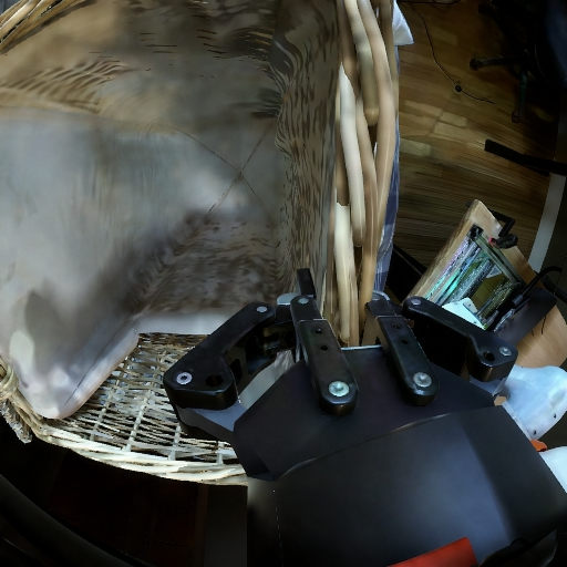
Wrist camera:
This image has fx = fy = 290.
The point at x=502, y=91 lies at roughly 103.6 centimetres from the camera.
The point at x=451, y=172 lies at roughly 126.5 centimetres from the camera.
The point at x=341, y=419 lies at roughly 7.2 centimetres from the camera.
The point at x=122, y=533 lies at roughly 106.8 centimetres from the camera.
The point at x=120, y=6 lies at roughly 9.1 centimetres from the camera.
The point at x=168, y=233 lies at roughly 51.9 centimetres from the camera.
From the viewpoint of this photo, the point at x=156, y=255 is 47.2 centimetres away.
